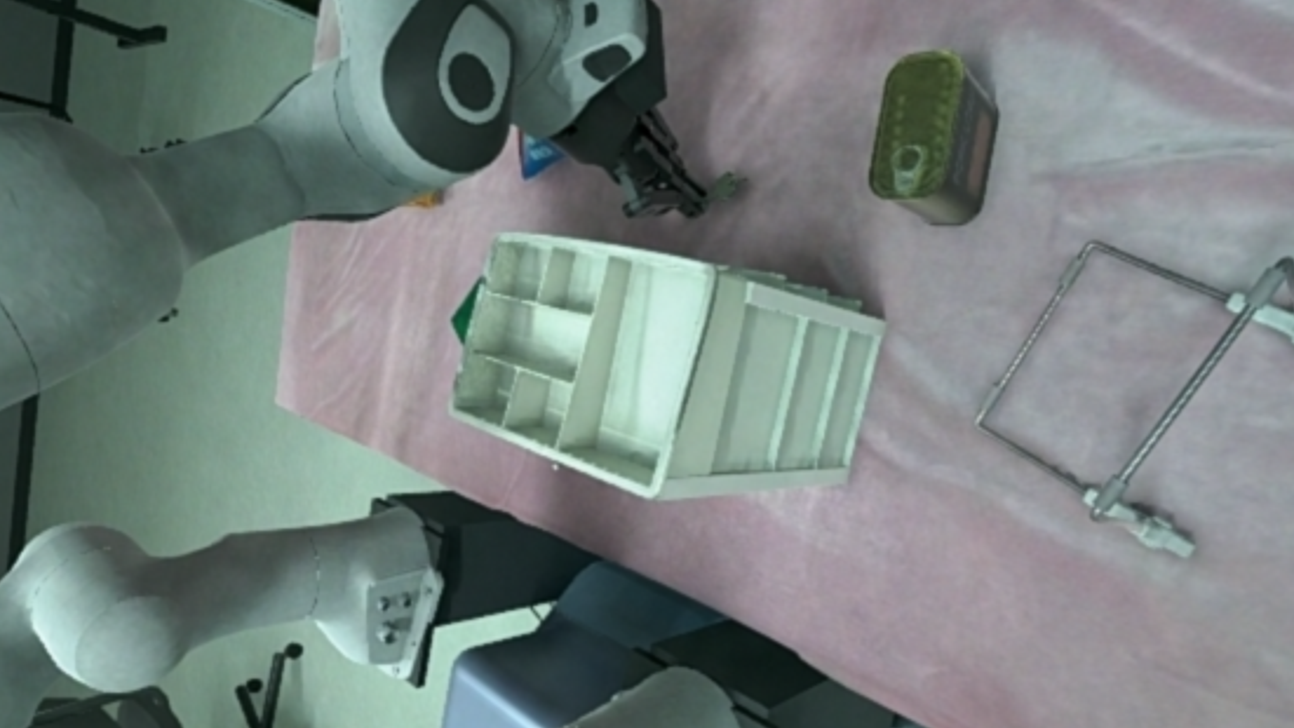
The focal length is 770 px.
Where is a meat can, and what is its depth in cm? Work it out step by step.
Position in the image: (914, 160)
Opposite edges: (921, 220), (950, 52)
Size in the image = sqrt((950 - 921)**2 + (220 - 52)**2) = 170 px
Physical size ~ 11.2 cm
Depth = focal length * physical size / size in the image = 770 * 11.2 / 170 = 50.7 cm
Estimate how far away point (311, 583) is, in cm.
87.4
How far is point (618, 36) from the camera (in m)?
0.504
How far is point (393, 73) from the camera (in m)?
0.426
